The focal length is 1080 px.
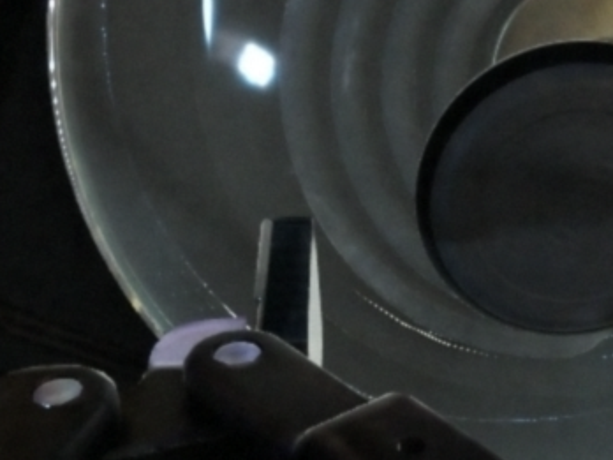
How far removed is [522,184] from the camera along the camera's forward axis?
0.179 m

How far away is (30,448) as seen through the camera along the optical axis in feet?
0.340

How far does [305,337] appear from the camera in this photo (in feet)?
0.414

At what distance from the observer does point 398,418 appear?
97mm

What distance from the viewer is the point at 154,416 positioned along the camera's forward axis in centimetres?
11.8

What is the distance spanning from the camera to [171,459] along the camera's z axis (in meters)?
0.113

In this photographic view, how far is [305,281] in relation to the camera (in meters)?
0.138

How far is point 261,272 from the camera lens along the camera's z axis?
143 mm

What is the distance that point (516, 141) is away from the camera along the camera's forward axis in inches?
6.94
